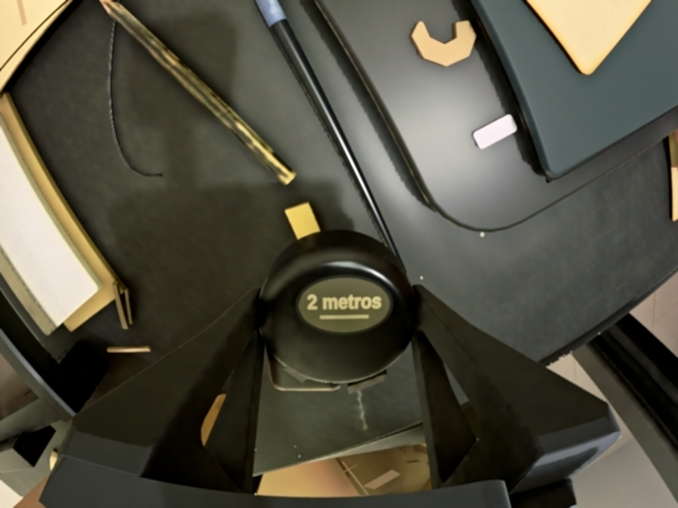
Is the point at 225,160 less than 24 centimeters away from where the picture was taken? (Y/N)

Y

Find the depth of the point at 604,282. Tell me briefly.

About 18.1 centimeters from the camera.

Less than 5.7 centimeters from the camera: is that where the black tape measure located at 346,329 is? (Y/N)

N

How far is the paintbrush located at 304,75 from where the picture was taken? Tell me briefly.

12.7 centimeters.

Would you say the point at 347,96 lies more than 30 centimeters from where the camera is? (Y/N)

N

What's the distance from my viewpoint to the small tan curved offcut located at 437,55? Tell me briefly.

Close to 11.2 centimeters.

Measure the small tan curved offcut located at 437,55 to the paintbrush located at 304,75, straight line. Tell me briefly.

~5.2 centimeters

What's the distance from my viewpoint to the point at 664,88? Answer in a sentence.

The depth is 10.1 centimeters.

